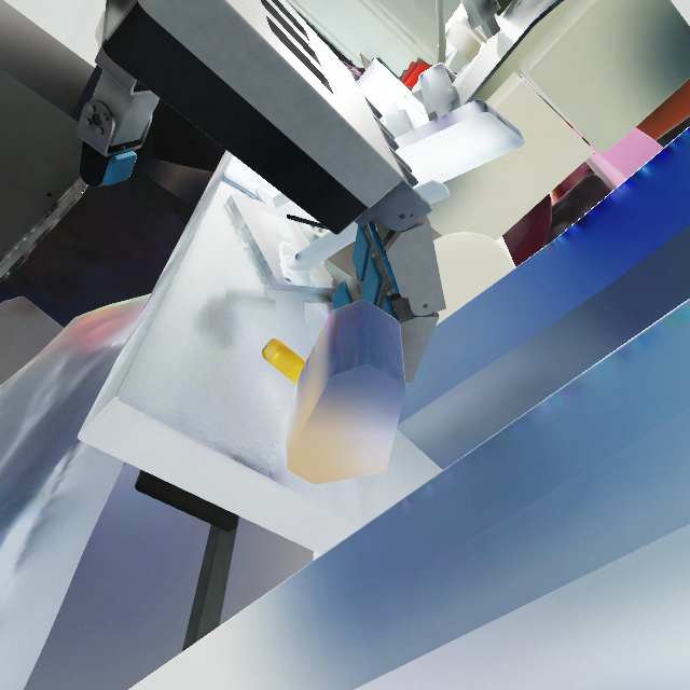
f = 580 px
Figure out whether point (583, 254) or point (276, 218) is nearer the camera.
A. point (276, 218) B. point (583, 254)
B. point (583, 254)
Tell me which of point (86, 515) and the flat rectangular slab at (281, 233) is more distant from the lens.
A. point (86, 515) B. the flat rectangular slab at (281, 233)
B. the flat rectangular slab at (281, 233)
is point (492, 56) nearer to camera compared to point (488, 126)
A. Yes B. No
B. No
Check which of point (418, 130) and point (225, 562) is farther from the camera.
A. point (418, 130) B. point (225, 562)
B. point (225, 562)
how far point (418, 130) from the flat rectangular slab at (281, 233)
A. 16.4 centimetres B. 8.3 centimetres C. 32.3 centimetres D. 4.2 centimetres
A. 16.4 centimetres
